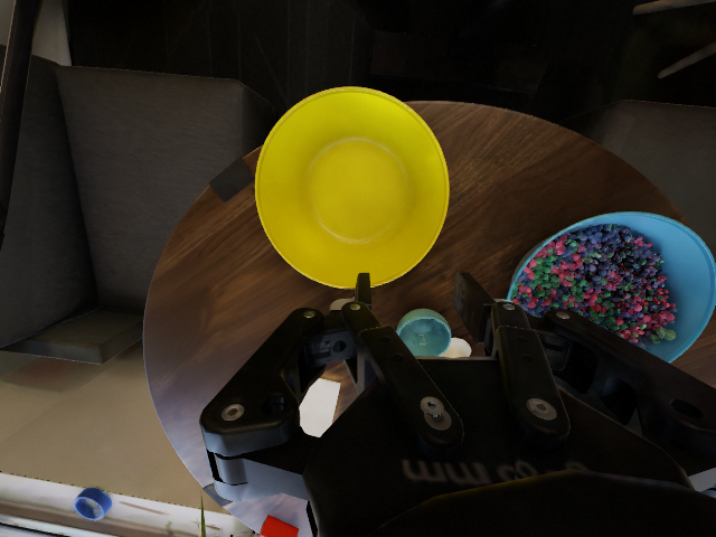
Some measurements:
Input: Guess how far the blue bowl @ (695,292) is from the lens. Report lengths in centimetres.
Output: ~26.2 cm
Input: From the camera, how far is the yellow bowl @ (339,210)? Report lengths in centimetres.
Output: ~32.6 cm
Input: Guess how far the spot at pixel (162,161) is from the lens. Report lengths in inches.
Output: ~39.8 in
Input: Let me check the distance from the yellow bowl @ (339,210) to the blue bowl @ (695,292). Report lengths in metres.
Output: ~0.344 m
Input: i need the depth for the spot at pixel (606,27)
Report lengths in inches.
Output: ~42.4 in
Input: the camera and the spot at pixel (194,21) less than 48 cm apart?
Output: No
